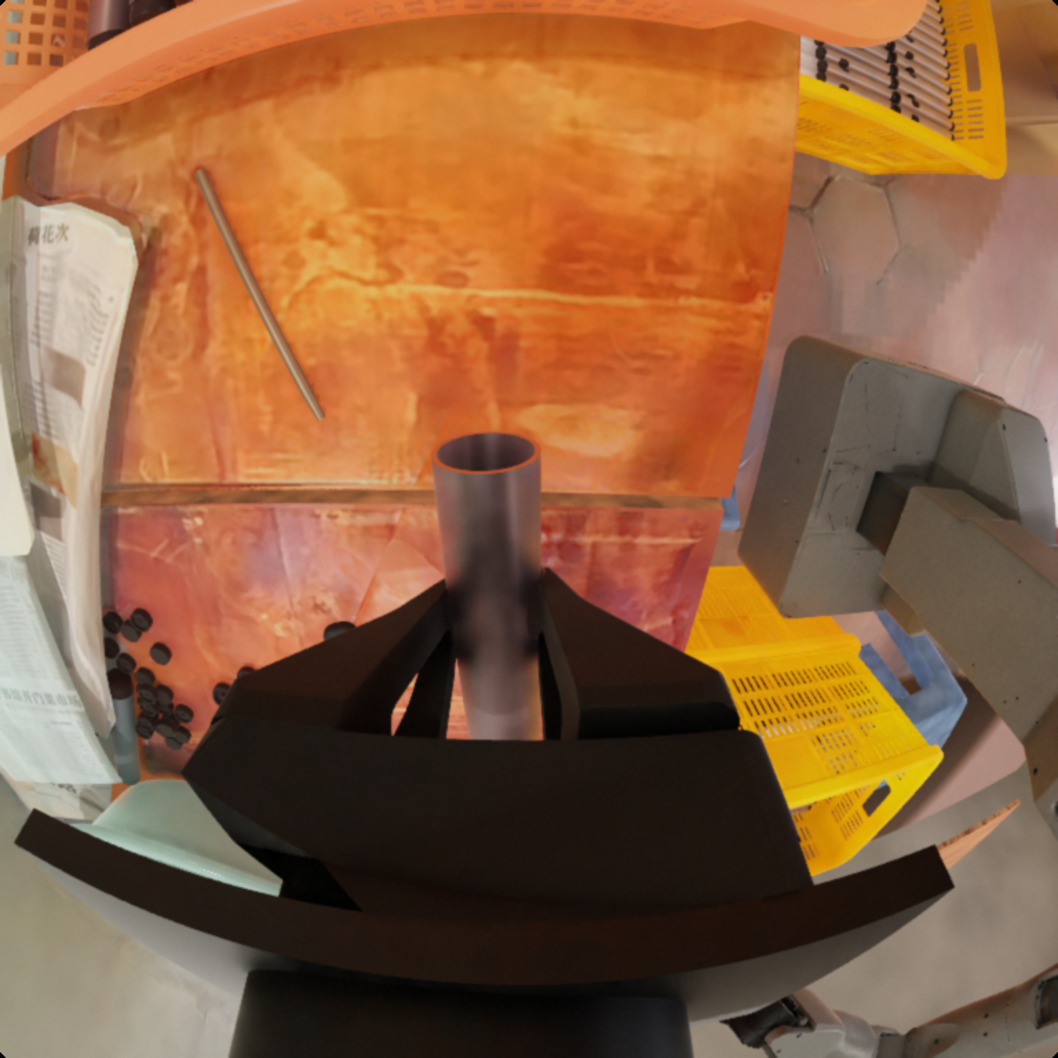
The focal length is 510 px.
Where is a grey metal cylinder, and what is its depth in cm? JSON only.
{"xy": [478, 569], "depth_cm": 10.6}
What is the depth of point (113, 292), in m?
0.146
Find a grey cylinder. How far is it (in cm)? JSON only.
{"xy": [124, 748], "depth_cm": 27.9}
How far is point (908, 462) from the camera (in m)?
0.736
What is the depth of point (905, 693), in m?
1.107
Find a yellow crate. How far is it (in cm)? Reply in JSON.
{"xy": [893, 157], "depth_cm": 55.9}
